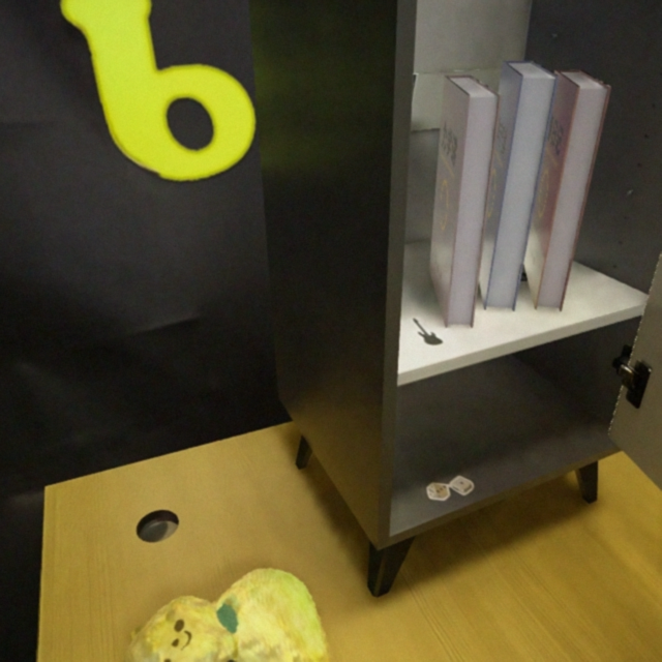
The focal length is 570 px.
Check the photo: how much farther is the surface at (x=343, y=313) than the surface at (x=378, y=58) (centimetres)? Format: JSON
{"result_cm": 16.0}
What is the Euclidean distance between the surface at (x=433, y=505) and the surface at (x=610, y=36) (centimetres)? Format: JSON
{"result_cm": 57.9}
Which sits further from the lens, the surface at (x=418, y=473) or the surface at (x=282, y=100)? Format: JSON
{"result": "surface at (x=418, y=473)"}
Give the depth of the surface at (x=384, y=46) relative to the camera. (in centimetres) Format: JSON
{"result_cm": 39.2}
